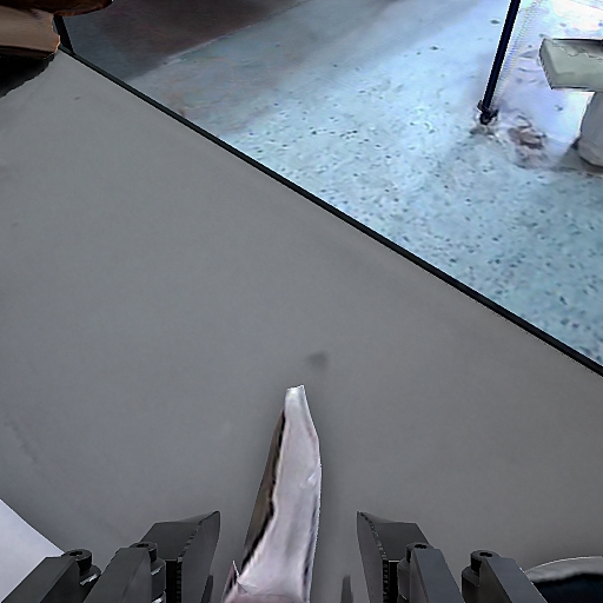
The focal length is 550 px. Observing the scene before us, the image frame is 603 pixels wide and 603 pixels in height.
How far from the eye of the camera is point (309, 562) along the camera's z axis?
18.8cm

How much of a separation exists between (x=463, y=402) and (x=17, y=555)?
6.85 inches

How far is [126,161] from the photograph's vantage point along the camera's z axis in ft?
1.12

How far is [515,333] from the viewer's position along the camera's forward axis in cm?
25.6

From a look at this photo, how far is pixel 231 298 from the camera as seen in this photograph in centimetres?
27.1

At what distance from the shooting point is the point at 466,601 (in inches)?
4.36

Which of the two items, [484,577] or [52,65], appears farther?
[52,65]

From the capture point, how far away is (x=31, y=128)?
36.5 cm

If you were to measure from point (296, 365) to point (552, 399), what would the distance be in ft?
0.36

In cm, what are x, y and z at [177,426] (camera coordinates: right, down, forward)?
(-5.1, 5.2, 22.7)

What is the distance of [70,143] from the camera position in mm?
355

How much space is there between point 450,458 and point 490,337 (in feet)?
0.21

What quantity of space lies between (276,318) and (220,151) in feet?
0.46

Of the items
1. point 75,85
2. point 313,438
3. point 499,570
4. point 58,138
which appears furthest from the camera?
point 75,85

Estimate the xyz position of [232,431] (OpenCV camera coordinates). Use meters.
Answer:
(-0.028, 0.054, 0.225)

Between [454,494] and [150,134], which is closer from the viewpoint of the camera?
[454,494]

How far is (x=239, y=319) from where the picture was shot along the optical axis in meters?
0.26
